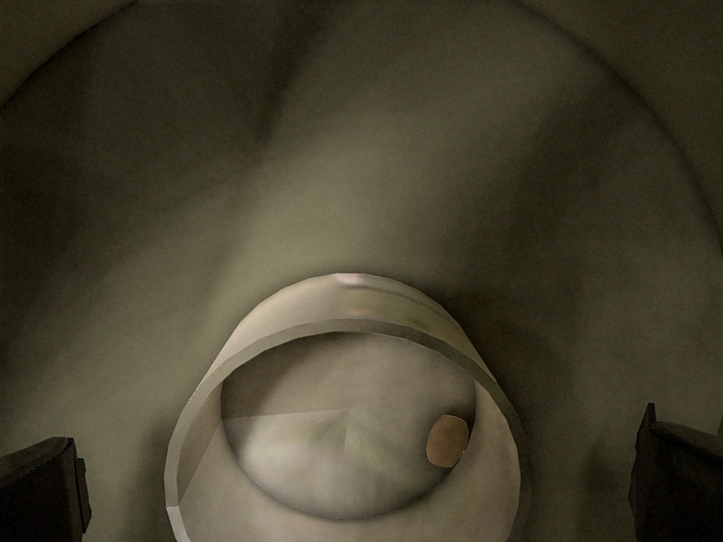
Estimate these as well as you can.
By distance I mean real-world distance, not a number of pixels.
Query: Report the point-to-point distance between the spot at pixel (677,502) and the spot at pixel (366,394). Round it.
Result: Approx. 5cm.
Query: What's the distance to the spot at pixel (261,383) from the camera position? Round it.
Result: Approx. 10cm.
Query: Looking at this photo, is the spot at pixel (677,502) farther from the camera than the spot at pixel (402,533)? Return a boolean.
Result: False
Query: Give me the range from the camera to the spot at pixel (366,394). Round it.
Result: Approx. 10cm.
